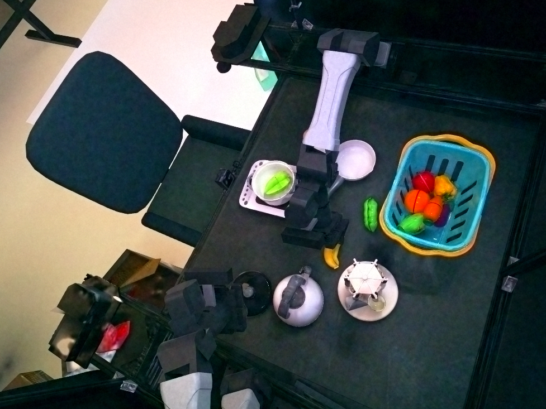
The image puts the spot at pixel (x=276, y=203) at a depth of 91.0 centimetres.
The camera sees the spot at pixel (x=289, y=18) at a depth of 119.3 centimetres.
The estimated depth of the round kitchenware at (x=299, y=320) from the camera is 79.7 centimetres.
